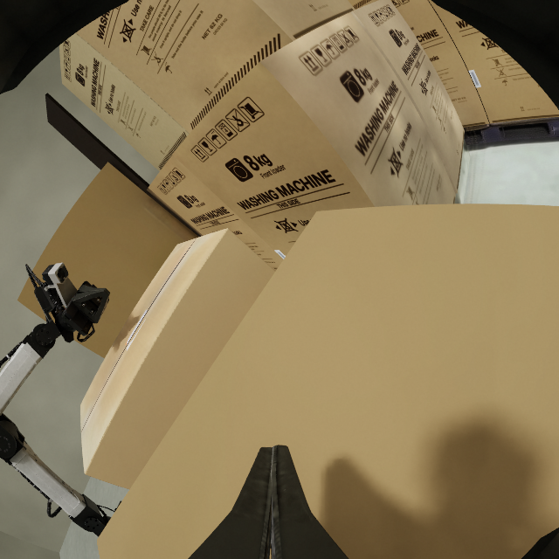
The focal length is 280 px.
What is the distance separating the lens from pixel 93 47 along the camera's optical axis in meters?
0.77

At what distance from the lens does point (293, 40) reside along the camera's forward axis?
21.84 inches

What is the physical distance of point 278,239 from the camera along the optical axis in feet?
3.86

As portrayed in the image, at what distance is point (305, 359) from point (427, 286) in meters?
0.09

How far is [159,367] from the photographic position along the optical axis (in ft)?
1.28

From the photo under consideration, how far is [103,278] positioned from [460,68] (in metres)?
2.55

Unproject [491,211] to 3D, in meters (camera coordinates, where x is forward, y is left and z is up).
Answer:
(0.142, -0.136, 0.043)

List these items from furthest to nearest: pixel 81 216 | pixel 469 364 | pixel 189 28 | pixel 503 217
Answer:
pixel 81 216
pixel 189 28
pixel 503 217
pixel 469 364

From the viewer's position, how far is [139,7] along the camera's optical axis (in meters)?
0.55

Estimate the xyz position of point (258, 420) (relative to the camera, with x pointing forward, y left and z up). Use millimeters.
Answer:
(174, 14, -95)

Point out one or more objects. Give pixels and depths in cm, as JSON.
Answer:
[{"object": "big brown appliance carton", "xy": [320, 148], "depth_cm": 64.5}]

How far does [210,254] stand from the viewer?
44.5 centimetres

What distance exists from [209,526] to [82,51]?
5.539ft

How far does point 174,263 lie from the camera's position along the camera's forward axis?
22.88 inches

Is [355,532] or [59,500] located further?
[59,500]

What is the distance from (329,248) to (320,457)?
0.17 meters

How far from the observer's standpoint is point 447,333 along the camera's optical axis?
4.92 inches

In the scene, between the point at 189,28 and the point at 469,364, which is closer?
the point at 469,364
